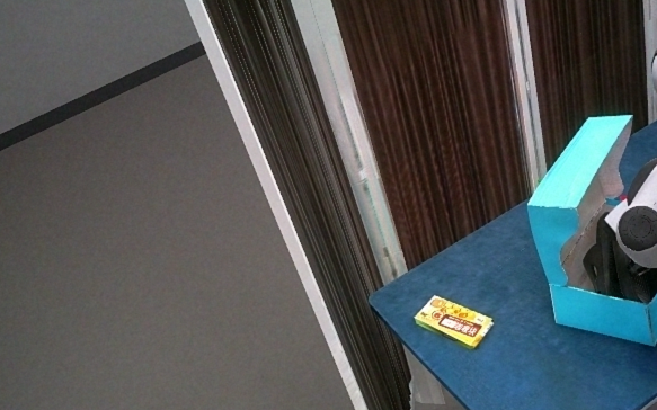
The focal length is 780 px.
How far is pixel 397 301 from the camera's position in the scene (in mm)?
1717

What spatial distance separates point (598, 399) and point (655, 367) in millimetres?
122

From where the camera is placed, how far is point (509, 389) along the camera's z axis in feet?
4.746

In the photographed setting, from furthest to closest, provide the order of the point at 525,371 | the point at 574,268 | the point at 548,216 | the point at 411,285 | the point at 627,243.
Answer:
the point at 411,285
the point at 574,268
the point at 525,371
the point at 548,216
the point at 627,243

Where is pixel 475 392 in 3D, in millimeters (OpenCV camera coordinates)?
(279, 356, 1464)

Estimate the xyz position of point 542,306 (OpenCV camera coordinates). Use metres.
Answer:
(0.440, 0.209, 1.582)

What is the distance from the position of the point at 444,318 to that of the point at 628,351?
365mm

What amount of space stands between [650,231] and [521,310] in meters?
0.445

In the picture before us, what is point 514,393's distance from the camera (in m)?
1.436

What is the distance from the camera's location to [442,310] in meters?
1.628

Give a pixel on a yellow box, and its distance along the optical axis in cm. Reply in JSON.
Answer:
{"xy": [459, 317], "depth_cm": 160.2}

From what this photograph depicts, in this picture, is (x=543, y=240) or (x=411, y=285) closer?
(x=543, y=240)

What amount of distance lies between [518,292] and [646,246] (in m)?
0.458

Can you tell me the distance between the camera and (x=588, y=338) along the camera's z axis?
1.486 metres

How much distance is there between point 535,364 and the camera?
1474mm

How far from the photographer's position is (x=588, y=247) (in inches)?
63.53

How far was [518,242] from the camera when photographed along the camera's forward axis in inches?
68.98

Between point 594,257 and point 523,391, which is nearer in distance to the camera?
point 523,391
